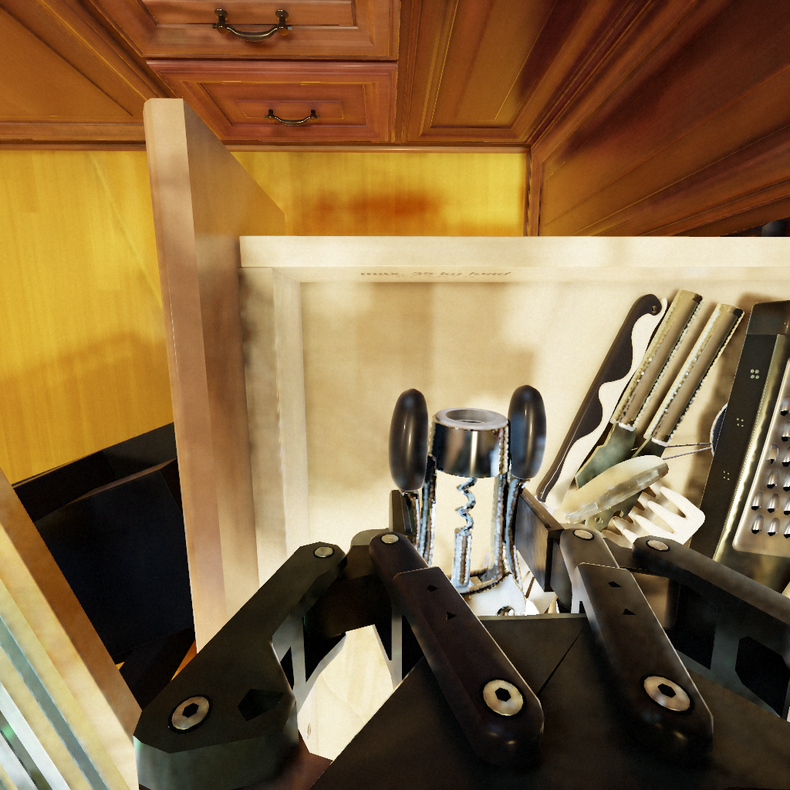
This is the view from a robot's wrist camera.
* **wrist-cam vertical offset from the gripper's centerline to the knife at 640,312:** up: 8 centimetres
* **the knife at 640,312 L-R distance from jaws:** right: 15 centimetres
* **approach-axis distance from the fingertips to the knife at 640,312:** 12 centimetres
